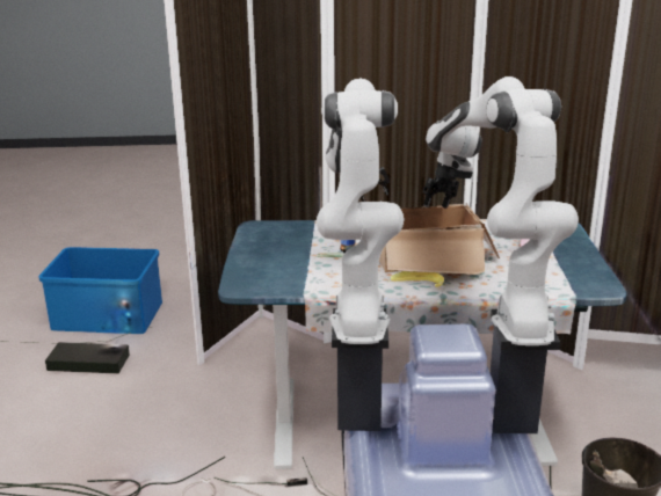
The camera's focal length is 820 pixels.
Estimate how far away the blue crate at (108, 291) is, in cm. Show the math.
Physical size: about 59.6 cm
Opposite edges: (43, 288), (161, 291)
Size in the image = sqrt((161 - 43)^2 + (291 - 288)^2) = 118 px
Depth = focal length * physical size / size in the image = 820 * 59.6 / 118 = 414.2 cm
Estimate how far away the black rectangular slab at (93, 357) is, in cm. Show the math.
Physical size: about 36.4 cm
Opposite edges: (47, 356), (126, 359)
Size in the image = sqrt((126 - 47)^2 + (359 - 356)^2) = 79 px
Depth = focal length * physical size / size in the image = 820 * 36.4 / 79 = 377.8 cm
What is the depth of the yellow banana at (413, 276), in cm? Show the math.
Physical size: about 16.7 cm
Opposite edges: (395, 274), (444, 281)
Size in the image = sqrt((444 - 395)^2 + (281 - 274)^2) = 49 px
Depth = focal length * physical size / size in the image = 820 * 16.7 / 49 = 279.5 cm
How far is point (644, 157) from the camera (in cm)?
324.9
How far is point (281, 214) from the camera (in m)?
3.903
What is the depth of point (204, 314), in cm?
378.8
